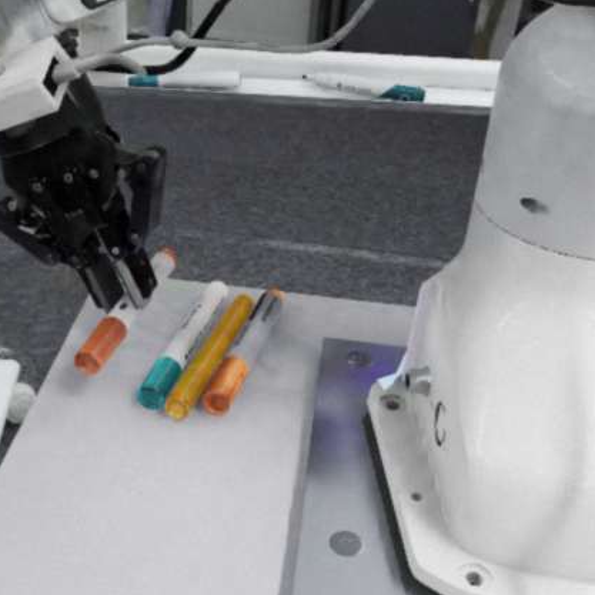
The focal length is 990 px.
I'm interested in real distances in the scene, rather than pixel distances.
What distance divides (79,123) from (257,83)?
49.5 cm

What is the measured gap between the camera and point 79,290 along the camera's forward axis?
6.898 ft

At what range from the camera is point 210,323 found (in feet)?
2.263

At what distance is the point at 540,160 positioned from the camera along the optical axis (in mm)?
465

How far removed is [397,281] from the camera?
88.63 inches

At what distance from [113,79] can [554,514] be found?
0.699 metres

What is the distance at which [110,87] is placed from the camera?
99.4cm

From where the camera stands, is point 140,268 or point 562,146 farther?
point 140,268

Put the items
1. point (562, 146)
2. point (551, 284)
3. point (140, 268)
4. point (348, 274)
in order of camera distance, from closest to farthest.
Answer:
1. point (562, 146)
2. point (551, 284)
3. point (140, 268)
4. point (348, 274)

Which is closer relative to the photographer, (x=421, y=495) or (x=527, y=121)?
(x=527, y=121)

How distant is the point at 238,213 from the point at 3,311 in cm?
69.3

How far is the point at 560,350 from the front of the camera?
47.9 cm

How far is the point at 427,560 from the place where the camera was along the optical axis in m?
0.481

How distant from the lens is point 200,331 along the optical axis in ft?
2.199

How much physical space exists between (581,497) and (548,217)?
0.130 meters

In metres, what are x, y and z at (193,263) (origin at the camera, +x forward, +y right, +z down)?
(2.241, -0.237, -0.078)

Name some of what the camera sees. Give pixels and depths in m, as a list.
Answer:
- white marker (199, 320): 0.675 m
- orange cylinder (214, 357): 0.645 m

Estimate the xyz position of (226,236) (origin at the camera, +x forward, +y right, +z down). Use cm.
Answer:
(236.2, -17.1, -14.7)
